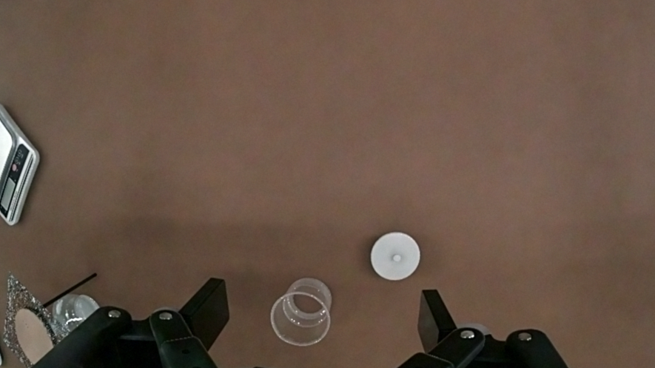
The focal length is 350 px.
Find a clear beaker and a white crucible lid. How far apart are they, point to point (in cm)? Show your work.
Clear beaker: pixel (308, 326), depth ≈ 34.5 cm
White crucible lid: pixel (394, 258), depth ≈ 33.6 cm
Gap in the image plane ≈ 12.4 cm
Depth gap = 34.5 − 33.6 = 0.9 cm
Distance = √(gap in the image plane² + depth gap²) = √(12.4² + 0.9²) = 12.4 cm
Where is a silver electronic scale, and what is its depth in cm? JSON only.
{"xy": [12, 169], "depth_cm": 39.3}
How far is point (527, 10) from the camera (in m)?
0.42
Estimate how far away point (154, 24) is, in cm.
44.1
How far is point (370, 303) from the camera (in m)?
0.37
